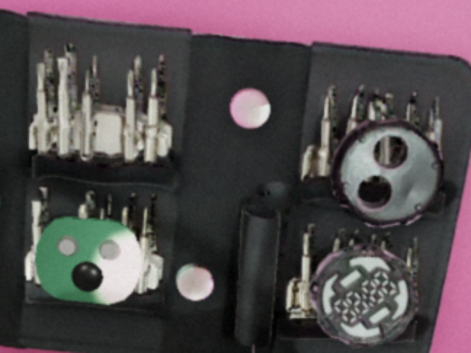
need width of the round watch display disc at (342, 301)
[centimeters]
Around 3.1 centimetres.

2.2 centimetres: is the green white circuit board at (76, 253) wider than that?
Yes.

